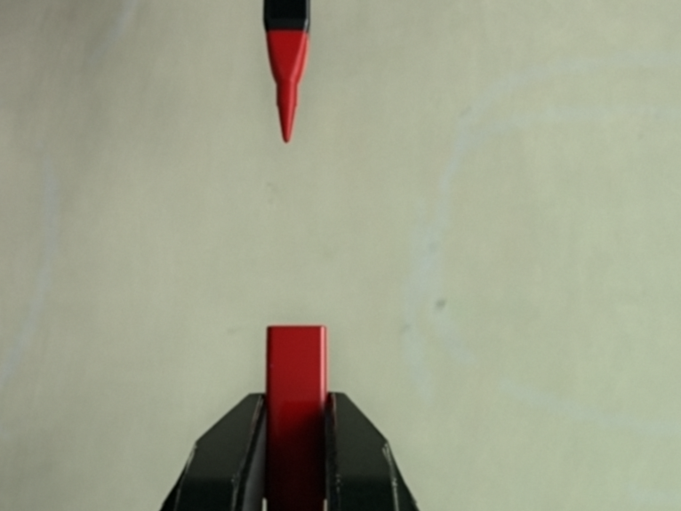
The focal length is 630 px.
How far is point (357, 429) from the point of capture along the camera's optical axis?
95 millimetres

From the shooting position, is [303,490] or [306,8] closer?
[303,490]

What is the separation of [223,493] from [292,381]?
0.030 metres

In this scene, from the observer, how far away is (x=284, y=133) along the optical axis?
128 mm

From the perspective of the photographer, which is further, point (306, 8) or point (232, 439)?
point (306, 8)

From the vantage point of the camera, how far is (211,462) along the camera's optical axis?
84 millimetres

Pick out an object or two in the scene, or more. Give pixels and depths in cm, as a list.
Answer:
- red marker cap (300, 465): 10.3 cm

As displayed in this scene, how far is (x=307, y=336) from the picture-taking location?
0.355ft

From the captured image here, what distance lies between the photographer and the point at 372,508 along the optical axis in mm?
77

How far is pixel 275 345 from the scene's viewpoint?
0.354ft

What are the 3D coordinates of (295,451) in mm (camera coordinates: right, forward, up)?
(-8, 104, -33)

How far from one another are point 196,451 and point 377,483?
0.086 ft

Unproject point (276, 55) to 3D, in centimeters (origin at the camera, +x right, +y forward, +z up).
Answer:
(-1.3, 12.9, 4.0)

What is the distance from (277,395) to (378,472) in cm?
2.9

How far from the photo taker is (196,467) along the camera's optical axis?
83mm

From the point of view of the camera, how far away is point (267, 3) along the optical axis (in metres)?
0.130
